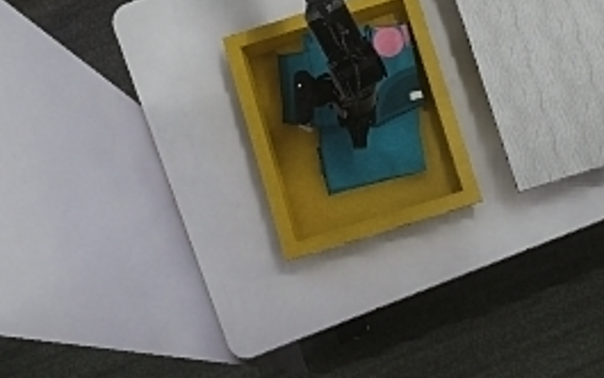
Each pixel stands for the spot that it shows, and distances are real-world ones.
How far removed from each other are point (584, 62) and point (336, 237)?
0.442m

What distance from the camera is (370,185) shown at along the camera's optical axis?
79.64 inches

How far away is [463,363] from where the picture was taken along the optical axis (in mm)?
2703

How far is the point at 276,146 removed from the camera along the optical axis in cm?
205.3

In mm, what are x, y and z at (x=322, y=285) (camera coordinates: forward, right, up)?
(2013, 31, -146)

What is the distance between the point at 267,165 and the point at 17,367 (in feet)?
3.568

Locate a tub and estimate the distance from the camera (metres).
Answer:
(317, 212), 2.027 metres

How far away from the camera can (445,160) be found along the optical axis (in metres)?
2.013

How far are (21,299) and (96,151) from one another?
1.694ft

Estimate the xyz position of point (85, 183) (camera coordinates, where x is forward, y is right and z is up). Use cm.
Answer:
(156.8, -25.2, 0.7)

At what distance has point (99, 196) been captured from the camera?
1606mm

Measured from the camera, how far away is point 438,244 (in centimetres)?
199.9

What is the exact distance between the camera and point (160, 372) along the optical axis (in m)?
2.786

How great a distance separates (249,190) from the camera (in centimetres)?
205.2
